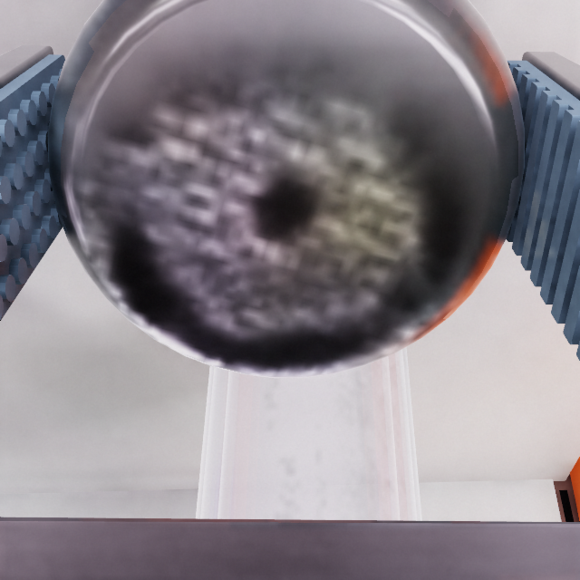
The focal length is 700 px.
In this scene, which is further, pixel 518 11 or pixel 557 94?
pixel 518 11

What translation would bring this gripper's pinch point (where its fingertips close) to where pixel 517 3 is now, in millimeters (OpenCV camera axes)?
(44, -28, 23)

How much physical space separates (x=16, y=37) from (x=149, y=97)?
0.08 meters

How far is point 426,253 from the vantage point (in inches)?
3.65

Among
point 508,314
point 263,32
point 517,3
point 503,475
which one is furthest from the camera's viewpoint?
point 503,475

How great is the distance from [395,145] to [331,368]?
3.5cm

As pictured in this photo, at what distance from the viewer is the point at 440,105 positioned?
83mm

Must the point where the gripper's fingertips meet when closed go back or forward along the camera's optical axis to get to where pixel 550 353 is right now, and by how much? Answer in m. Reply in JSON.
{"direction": "forward", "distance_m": 0.131}

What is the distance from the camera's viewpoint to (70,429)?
302 mm

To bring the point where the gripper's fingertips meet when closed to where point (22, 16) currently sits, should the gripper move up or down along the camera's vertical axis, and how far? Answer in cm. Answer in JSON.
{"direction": "up", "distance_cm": 2.7}

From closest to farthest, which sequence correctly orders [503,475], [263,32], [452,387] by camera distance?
[263,32], [452,387], [503,475]

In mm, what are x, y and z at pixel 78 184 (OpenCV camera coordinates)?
(-27, -13, 88)

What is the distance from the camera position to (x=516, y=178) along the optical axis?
90 millimetres

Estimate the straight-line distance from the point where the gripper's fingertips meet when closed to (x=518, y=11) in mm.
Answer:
58

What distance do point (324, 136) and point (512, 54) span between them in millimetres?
78

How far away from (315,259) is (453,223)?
0.02m

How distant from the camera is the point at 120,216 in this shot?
0.09m

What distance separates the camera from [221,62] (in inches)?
3.16

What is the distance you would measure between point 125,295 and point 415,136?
0.04 meters

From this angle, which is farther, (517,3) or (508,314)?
(508,314)

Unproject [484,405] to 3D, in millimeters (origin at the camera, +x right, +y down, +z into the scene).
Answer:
(77, 46, 276)

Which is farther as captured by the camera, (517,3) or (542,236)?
(517,3)

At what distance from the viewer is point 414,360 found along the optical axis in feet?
0.81

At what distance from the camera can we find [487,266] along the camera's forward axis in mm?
96

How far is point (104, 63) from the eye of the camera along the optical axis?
0.08 m

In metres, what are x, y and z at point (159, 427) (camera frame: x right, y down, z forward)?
(-0.056, 0.059, 0.299)

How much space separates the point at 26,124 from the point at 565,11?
104 mm
